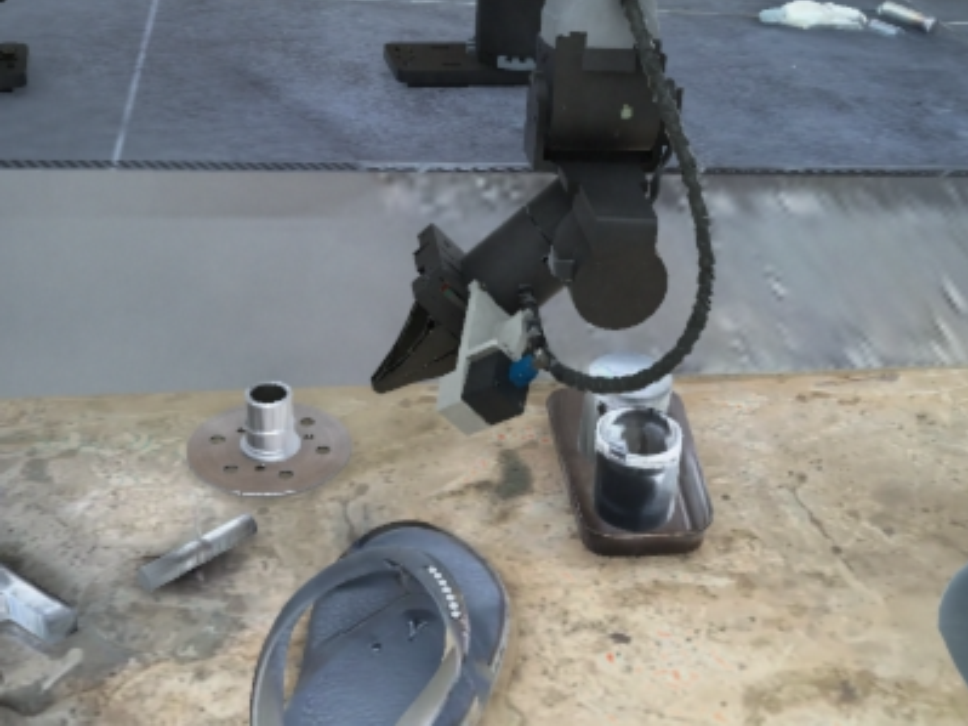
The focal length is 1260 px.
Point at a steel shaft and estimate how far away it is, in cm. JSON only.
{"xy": [163, 564], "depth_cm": 71.8}
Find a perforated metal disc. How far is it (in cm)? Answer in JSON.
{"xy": [270, 452], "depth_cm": 82.4}
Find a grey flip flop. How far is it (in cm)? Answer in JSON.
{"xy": [428, 625], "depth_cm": 70.1}
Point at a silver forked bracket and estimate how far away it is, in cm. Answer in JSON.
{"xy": [40, 605], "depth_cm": 67.5}
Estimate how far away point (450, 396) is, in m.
0.73
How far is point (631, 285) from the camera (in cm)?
72.1
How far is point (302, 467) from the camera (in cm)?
82.3
